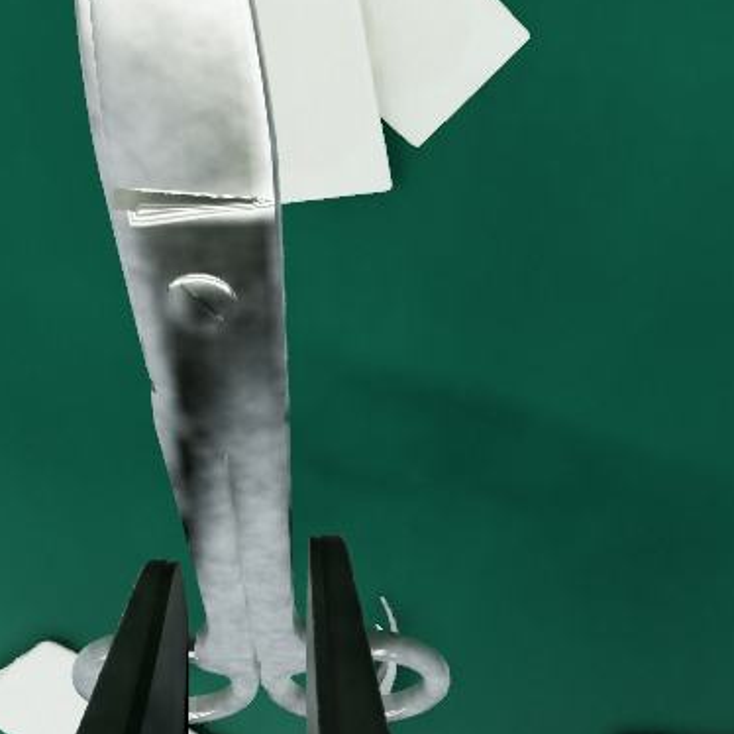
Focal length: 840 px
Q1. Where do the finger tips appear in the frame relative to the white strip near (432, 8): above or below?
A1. below

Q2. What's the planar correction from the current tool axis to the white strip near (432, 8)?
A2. 2.4 cm to the right; 6.0 cm up

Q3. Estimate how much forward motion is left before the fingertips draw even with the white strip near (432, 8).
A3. 5.1 cm

